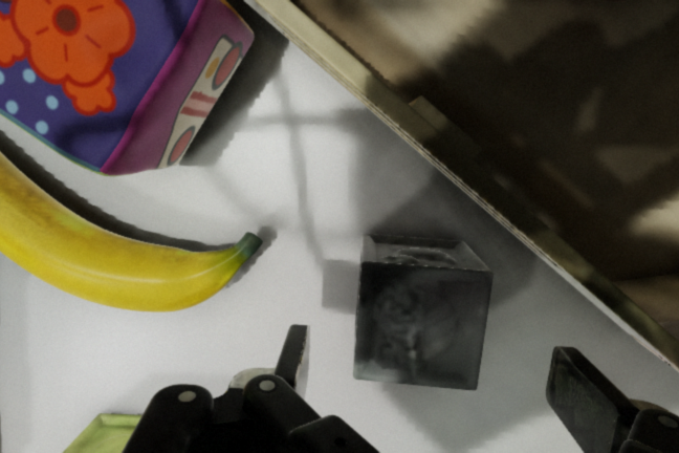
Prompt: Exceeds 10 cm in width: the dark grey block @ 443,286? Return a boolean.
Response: false

